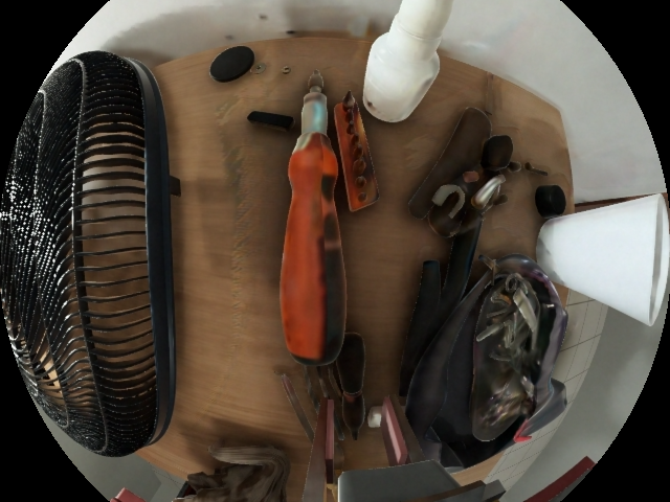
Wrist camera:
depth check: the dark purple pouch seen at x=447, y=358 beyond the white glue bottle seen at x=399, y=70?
yes
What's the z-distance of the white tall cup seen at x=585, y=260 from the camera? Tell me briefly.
That's 87 mm.
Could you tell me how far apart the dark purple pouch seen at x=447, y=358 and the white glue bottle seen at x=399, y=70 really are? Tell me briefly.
About 162 mm, straight-line.
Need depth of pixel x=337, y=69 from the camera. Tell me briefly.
136 mm.
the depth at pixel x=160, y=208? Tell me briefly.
The depth is 122 mm.
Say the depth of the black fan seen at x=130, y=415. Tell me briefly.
The depth is 92 mm.
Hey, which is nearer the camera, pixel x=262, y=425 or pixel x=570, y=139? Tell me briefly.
pixel x=262, y=425
